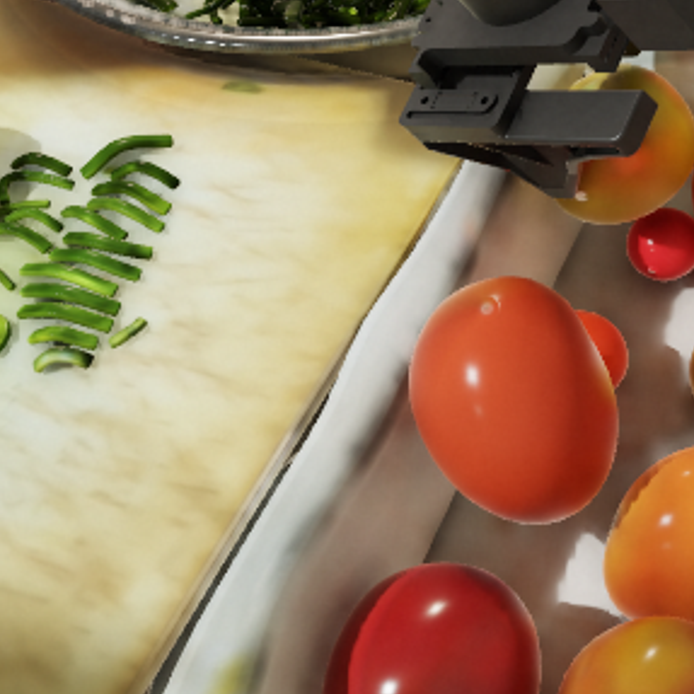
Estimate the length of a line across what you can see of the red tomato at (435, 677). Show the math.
Real span ≈ 6.8 cm
Endpoints: (324, 677), (541, 677)
Span in pixels = 541 - 324 = 217 px
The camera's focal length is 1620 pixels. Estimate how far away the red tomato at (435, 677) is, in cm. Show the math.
Depth = focal length · real span / span in pixels = 1620 · 6.8 / 217 = 50.8 cm
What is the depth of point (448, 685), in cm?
48.9
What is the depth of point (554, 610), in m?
0.572
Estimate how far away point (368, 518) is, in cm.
54.0
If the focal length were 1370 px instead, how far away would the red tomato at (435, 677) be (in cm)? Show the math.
Depth = focal length · real span / span in pixels = 1370 · 6.8 / 217 = 42.9 cm
